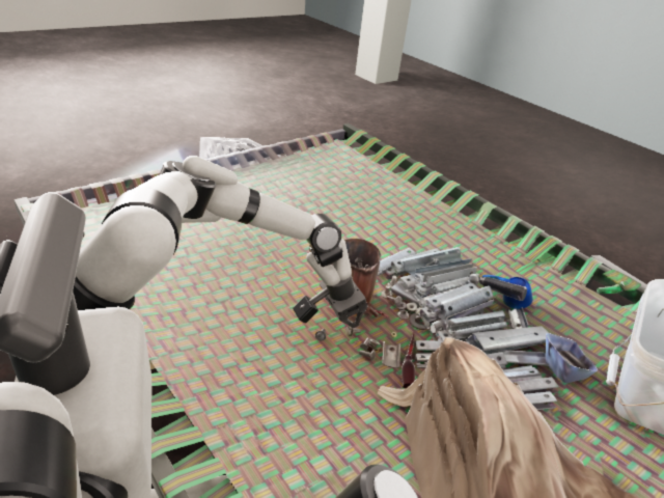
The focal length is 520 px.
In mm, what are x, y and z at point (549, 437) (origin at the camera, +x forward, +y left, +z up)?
(846, -353, -306)

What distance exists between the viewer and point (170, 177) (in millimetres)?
755

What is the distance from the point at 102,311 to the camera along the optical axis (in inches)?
21.75

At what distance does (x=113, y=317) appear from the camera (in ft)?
1.792

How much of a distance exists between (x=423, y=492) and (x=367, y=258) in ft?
1.892

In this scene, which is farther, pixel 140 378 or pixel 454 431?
pixel 454 431

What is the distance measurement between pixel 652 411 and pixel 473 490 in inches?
16.41

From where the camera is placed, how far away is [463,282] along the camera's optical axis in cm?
129.4

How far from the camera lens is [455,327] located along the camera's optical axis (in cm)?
117.0

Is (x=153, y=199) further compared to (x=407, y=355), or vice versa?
(x=407, y=355)

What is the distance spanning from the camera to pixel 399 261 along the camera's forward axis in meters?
1.361

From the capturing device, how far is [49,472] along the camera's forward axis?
30.5 cm

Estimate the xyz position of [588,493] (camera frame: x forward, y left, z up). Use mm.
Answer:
(844, -417, -396)

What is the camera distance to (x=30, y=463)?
0.301m

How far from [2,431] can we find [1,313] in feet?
0.255

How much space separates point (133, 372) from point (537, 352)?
917mm

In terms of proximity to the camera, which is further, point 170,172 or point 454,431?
point 454,431
